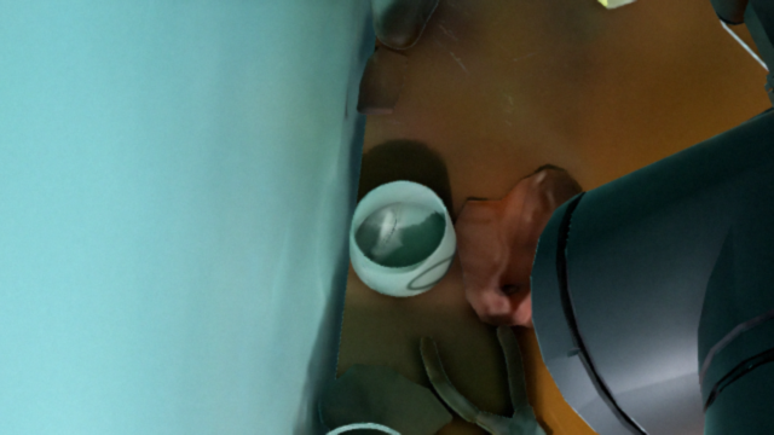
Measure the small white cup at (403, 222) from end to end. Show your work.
Physical size ≈ 6.6 cm
Edge pixels: (403, 181), (403, 296)
Apparent size = 296 - 181 = 115 px
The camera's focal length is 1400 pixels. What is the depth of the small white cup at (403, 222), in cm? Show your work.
Distance from the camera = focal length · physical size / apparent size = 1400 · 6.6 / 115 = 80.3 cm
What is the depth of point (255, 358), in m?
0.60
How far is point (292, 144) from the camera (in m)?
0.67
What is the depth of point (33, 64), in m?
0.33
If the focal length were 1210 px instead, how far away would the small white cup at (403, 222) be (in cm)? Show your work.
Distance from the camera = focal length · physical size / apparent size = 1210 · 6.6 / 115 = 69.4 cm
